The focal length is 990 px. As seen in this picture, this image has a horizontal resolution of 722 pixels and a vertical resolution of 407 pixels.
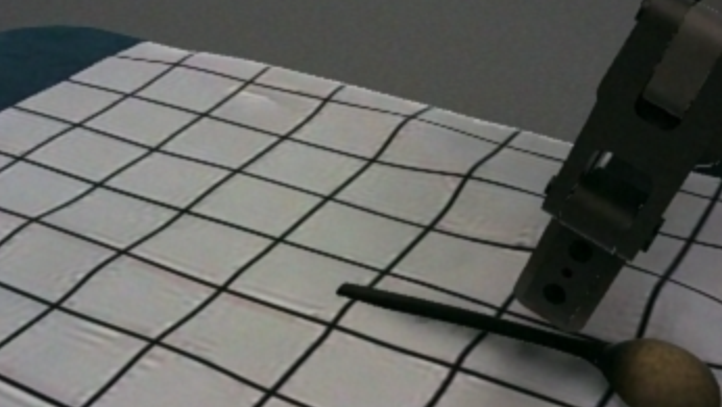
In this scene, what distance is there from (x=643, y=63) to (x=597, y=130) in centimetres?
1.8

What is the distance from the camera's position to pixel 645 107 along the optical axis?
211 mm

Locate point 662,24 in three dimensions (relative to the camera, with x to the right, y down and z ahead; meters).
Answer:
(0.059, -0.035, 0.196)

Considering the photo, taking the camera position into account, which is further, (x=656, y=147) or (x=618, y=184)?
(x=618, y=184)

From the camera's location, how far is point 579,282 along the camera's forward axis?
0.840 feet

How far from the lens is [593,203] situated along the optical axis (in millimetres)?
225

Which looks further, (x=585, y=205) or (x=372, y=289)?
(x=372, y=289)

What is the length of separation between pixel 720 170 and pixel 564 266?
36.2cm

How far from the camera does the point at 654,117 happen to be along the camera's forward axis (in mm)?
209

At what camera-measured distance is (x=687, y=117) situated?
0.202 metres

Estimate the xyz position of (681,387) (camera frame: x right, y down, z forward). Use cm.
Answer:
(9.9, 5.6, 30.2)

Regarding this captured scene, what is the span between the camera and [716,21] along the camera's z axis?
7.65 inches

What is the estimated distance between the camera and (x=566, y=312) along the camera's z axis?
262mm

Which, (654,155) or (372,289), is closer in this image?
(654,155)

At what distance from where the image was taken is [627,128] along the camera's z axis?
0.689 ft
